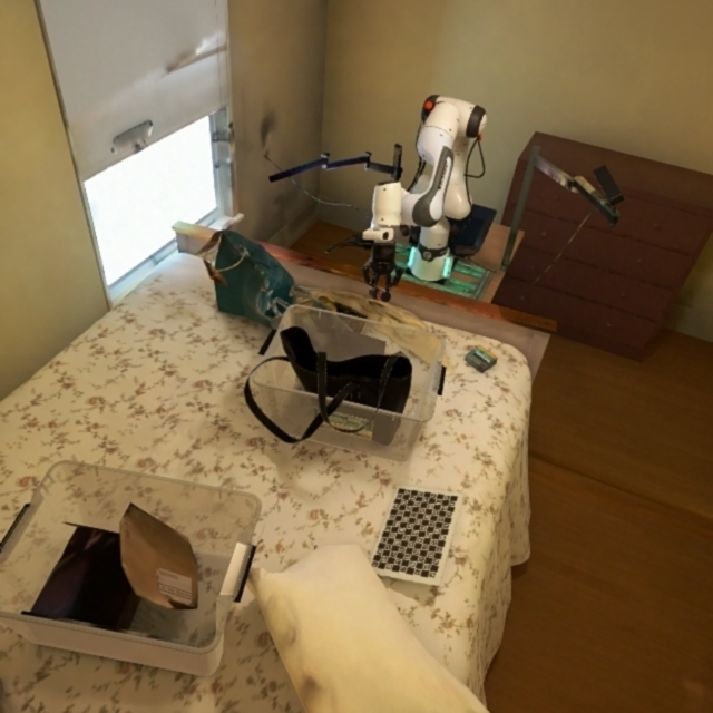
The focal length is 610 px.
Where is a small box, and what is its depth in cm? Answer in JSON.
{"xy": [474, 357], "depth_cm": 224.6}
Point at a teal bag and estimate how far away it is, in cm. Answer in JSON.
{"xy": [247, 265], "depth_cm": 218.8}
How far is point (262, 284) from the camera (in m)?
2.13
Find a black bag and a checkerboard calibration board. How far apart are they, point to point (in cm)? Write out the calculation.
Black bag: pixel (388, 390), depth ≈ 179.5 cm
Checkerboard calibration board: pixel (414, 541), depth ≈ 168.2 cm
Difference in the image plane ≈ 41.5 cm
Depth difference = 179.5 - 168.2 = 11.3 cm
Total distance = √(difference in the image plane² + depth difference²) = √(41.5² + 11.3²) = 43.0 cm
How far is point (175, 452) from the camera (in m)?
1.90
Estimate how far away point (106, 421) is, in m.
1.97
